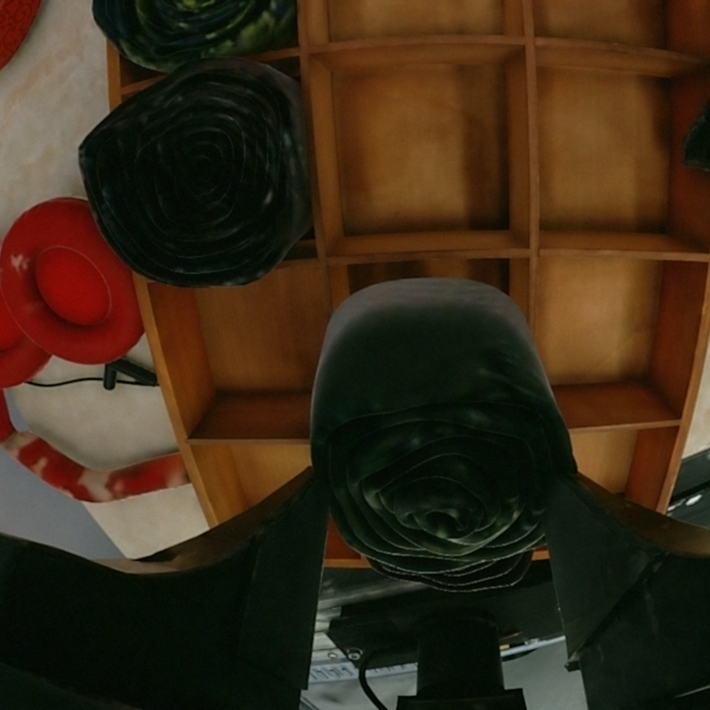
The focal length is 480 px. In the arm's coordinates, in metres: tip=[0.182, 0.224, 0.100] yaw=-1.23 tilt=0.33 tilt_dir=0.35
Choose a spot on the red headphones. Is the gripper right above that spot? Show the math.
Red headphones: pixel (83, 287)
Going straight down, the gripper lands at: (429, 326)
Error right in the picture ≈ -0.170 m
Error up in the picture ≈ 0.044 m
Picture right, in the arm's axes = (cos(yaw), sin(yaw)) = (cos(-1.23), sin(-1.23)) = (0.334, -0.942)
Picture up, in the arm's axes = (-sin(yaw), cos(yaw)) = (0.942, 0.334)
Move = error right * picture right + error up * picture up = -0.170 * (0.334, -0.942) + 0.044 * (0.942, 0.334) = (-0.015, 0.175) m
Goal = tip + move = (0.182, 0.224) + (-0.015, 0.175) = (0.167, 0.399) m
Distance to move = sqrt((-0.015)^2 + 0.175^2) = 0.176 m
Lined up (within 0.02 m)? 0.176 >= 0.02, so no
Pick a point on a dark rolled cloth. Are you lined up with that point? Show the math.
Dark rolled cloth: pixel (226, 166)
Going straight down, the gripper lands at: (429, 326)
Error right in the picture ≈ -0.070 m
Error up in the picture ≈ 0.089 m
Picture right, in the arm's axes = (cos(yaw), sin(yaw)) = (cos(-1.23), sin(-1.23)) = (0.334, -0.942)
Picture up, in the arm's axes = (-sin(yaw), cos(yaw)) = (0.942, 0.334)
Move = error right * picture right + error up * picture up = -0.070 * (0.334, -0.942) + 0.089 * (0.942, 0.334) = (0.060, 0.096) m
Goal = tip + move = (0.182, 0.224) + (0.060, 0.096) = (0.242, 0.320) m
Distance to move = sqrt(0.060^2 + 0.096^2) = 0.113 m
Lined up (within 0.02 m)? 0.113 >= 0.02, so no
